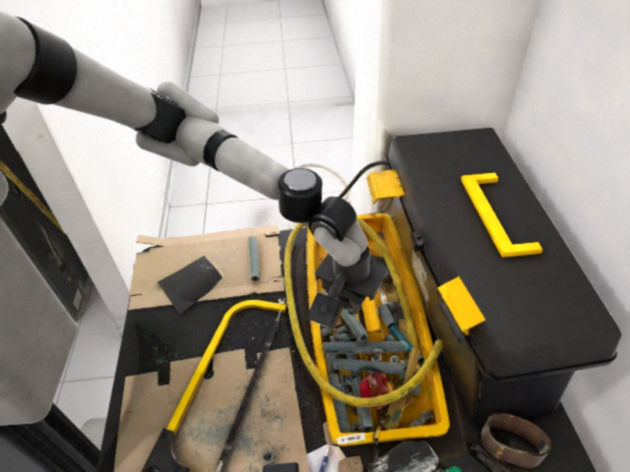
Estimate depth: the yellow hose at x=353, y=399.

~765 millimeters

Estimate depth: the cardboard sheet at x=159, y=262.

~1072 millimeters

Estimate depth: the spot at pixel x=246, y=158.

~718 millimeters

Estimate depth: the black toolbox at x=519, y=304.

~660 millimeters

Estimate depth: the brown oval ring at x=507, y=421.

~759 millimeters

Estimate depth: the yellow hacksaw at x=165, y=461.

~747 millimeters

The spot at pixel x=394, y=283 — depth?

~961 millimeters

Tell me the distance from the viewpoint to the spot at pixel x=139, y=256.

~1087 millimeters

